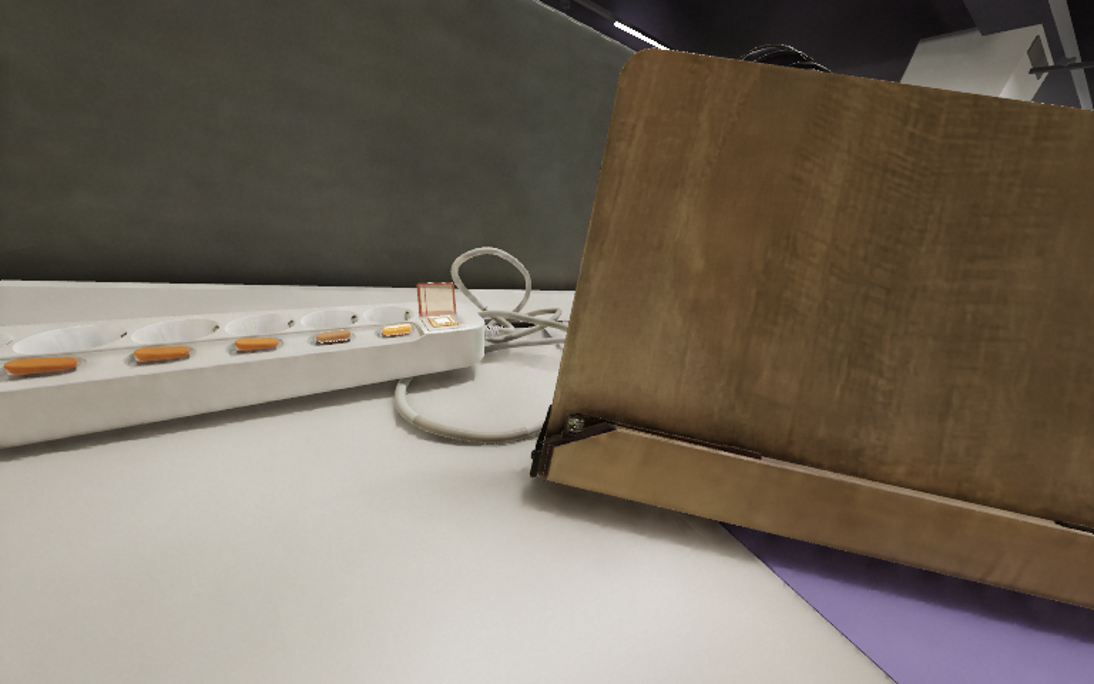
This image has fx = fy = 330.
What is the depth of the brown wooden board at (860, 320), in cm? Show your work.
Real size ≈ 26.2 cm
Edges: (809, 542), (916, 85)
Apparent size = sqrt((916 - 809)^2 + (542 - 85)^2) = 469 px
Depth = focal length * real size / apparent size = 330 * 26.2 / 469 = 18.4 cm
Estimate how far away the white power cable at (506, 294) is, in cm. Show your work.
Real size ≈ 11.1 cm
Edges: (482, 248), (528, 334)
Apparent size = sqrt((528 - 482)^2 + (334 - 248)^2) = 98 px
Depth = focal length * real size / apparent size = 330 * 11.1 / 98 = 37.4 cm
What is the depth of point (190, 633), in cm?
11.5
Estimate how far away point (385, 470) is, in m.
0.191
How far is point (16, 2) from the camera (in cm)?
27.2
